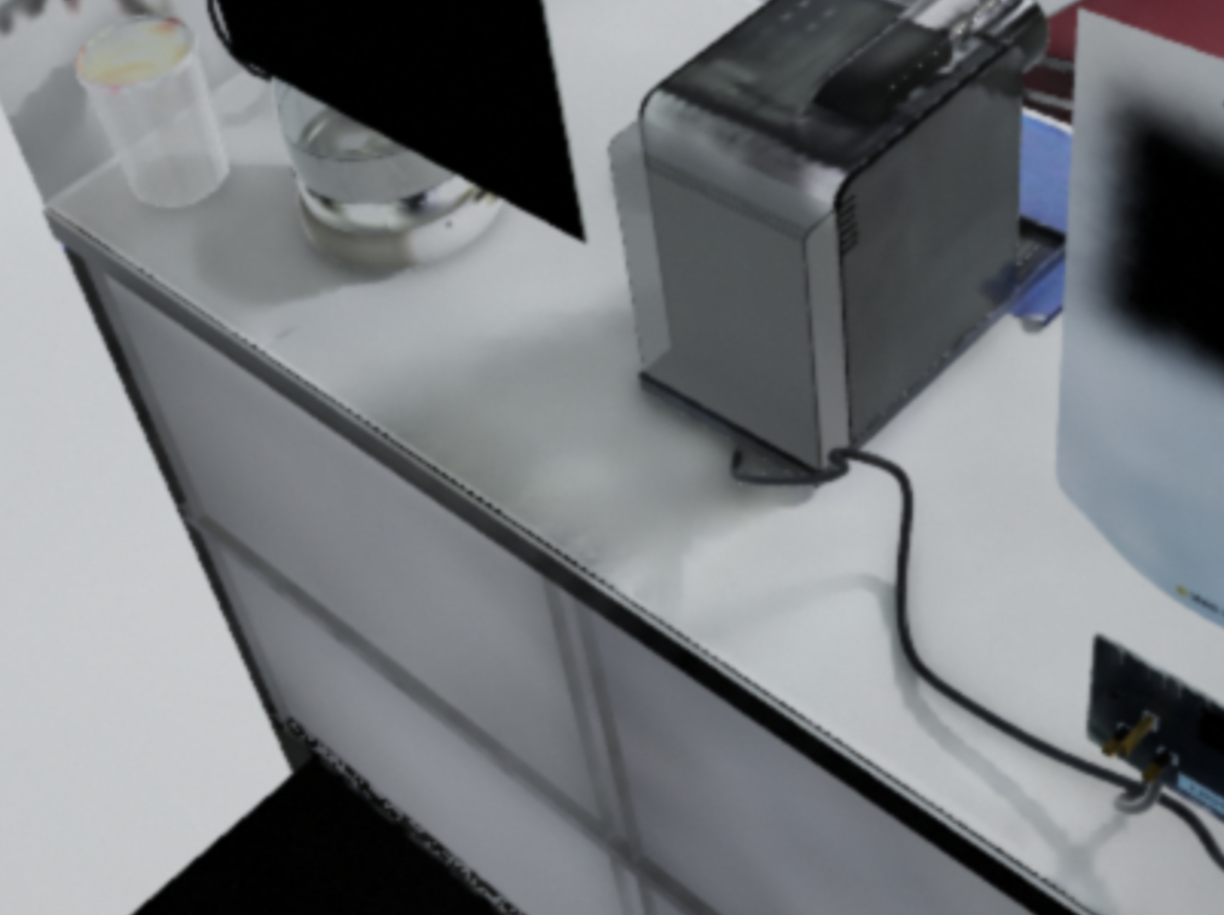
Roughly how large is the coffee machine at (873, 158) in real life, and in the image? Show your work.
Actual size ≈ 37.7 cm
Opposite edges: (638, 378), (1038, 6)
Size in pixels = √((1038 − 638)² + (378 − 6)²) = 546 px
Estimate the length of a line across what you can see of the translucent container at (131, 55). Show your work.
Actual size ≈ 10.6 cm
Opposite edges: (76, 74), (198, 33)
Size in pixels = √((198 − 76)² + (74 − 33)²) = 129 px
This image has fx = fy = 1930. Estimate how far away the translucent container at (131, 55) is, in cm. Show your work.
Depth = focal length × actual size ÷ size in pixels = 1930 × 10.6 ÷ 129 = 158.6 cm
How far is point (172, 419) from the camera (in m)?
1.862
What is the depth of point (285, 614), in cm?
198.4
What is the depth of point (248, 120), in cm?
175.2
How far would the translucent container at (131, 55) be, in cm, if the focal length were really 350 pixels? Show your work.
Depth = focal length × actual size ÷ size in pixels = 350 × 10.6 ÷ 129 = 28.8 cm
